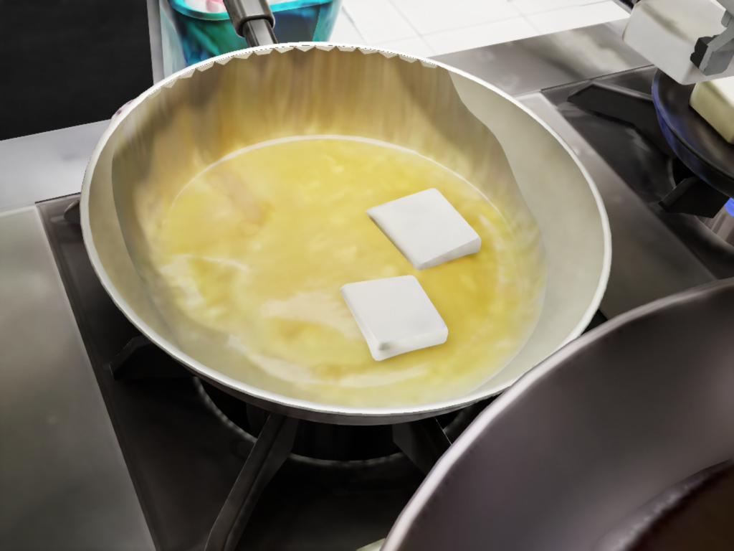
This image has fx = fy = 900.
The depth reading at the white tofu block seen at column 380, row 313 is 49 cm.
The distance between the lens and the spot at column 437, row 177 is 58 cm.
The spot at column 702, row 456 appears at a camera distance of 30 cm.
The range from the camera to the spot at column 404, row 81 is 59 cm.
